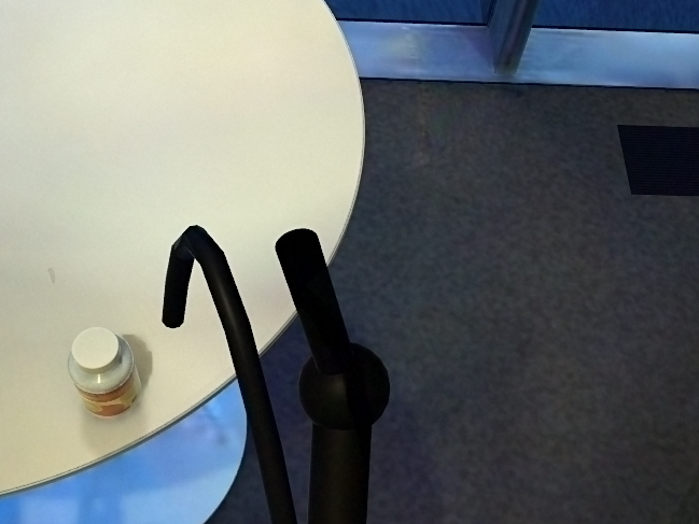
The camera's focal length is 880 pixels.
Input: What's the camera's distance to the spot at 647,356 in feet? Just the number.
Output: 6.8
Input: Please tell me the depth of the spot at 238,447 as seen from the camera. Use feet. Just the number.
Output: 6.2
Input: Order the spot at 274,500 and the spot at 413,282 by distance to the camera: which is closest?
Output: spot at 274,500
